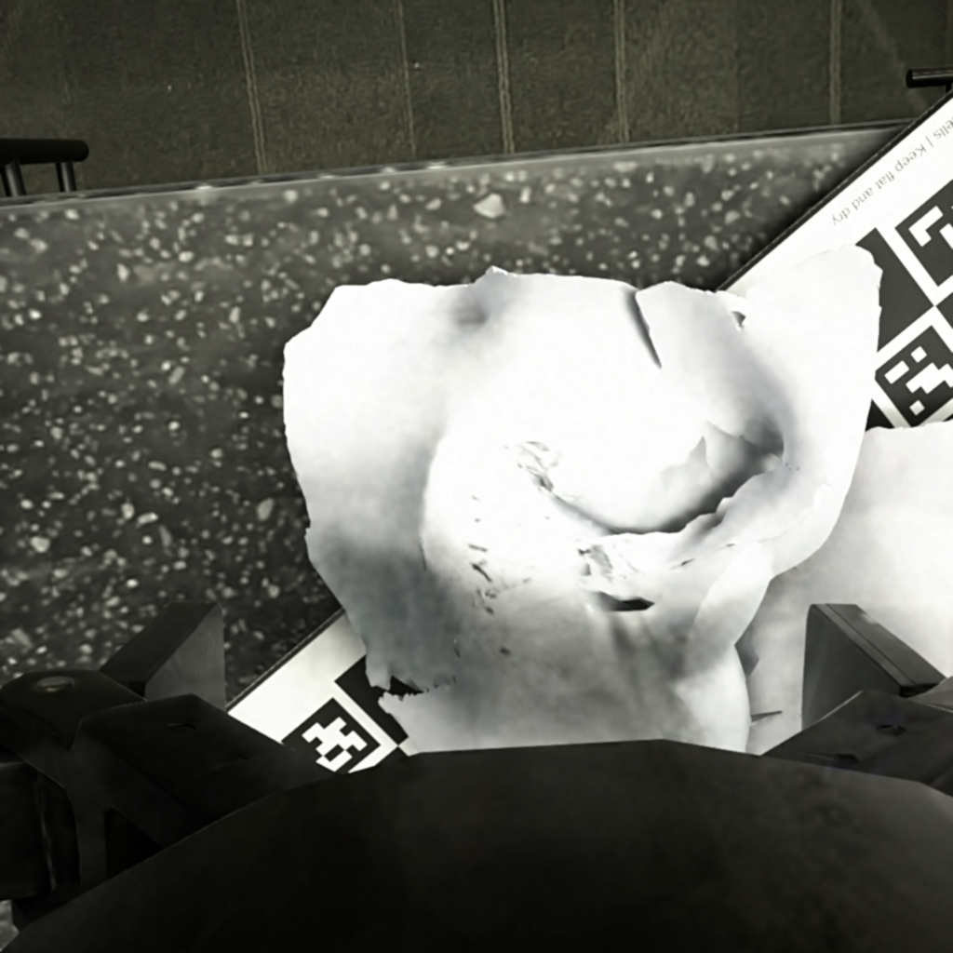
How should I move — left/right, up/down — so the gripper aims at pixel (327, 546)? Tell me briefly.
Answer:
3.3 cm to the left and 0.8 cm up should do it.
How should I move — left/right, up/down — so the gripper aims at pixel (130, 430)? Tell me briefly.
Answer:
7.6 cm to the left and 2.7 cm up should do it.
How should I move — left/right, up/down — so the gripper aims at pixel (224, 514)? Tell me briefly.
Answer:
5.8 cm to the left and 0.8 cm up should do it.
